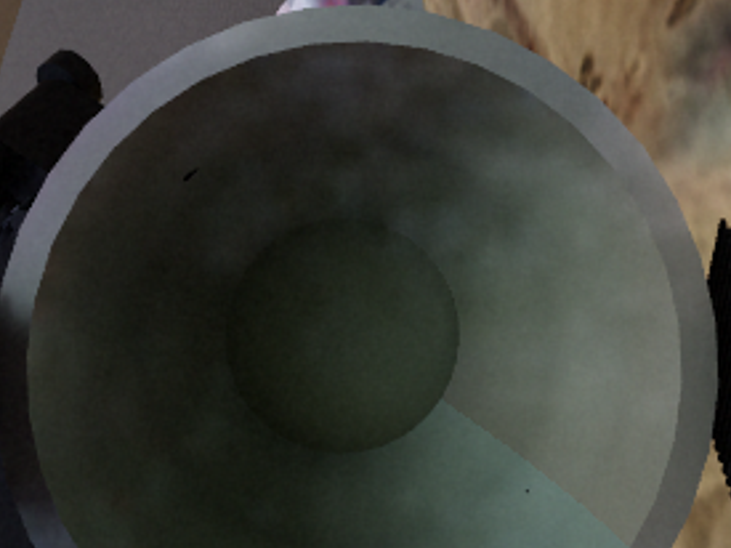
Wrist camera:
Seen from the camera, the small green container @ (485, 254) lies at a depth of 0.161 metres.
The camera is separated from pixel (477, 482) by 0.160 metres.
The Euclidean distance from pixel (330, 440) to the small green container @ (485, 254) measures 0.025 metres.
Given pixel (330, 440) and pixel (243, 41), the farther one from the lens is pixel (330, 440).
